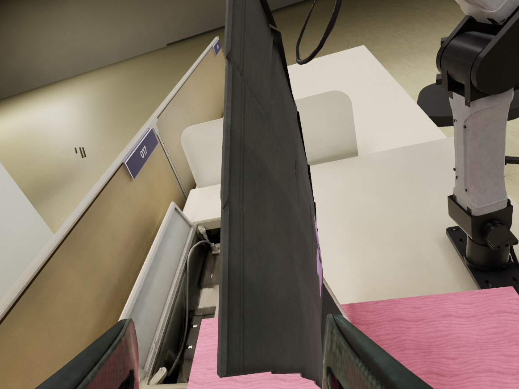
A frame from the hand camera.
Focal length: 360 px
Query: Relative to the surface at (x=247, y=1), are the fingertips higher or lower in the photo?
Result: lower
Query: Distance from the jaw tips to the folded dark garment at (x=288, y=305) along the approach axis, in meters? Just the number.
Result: 0.115
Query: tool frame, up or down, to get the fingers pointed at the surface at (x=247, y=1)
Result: up
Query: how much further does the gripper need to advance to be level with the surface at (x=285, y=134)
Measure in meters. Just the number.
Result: 0.210
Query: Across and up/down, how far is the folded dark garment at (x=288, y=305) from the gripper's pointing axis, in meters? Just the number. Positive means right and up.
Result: 0.039, -0.087
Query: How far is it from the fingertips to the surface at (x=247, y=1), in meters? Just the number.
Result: 0.205
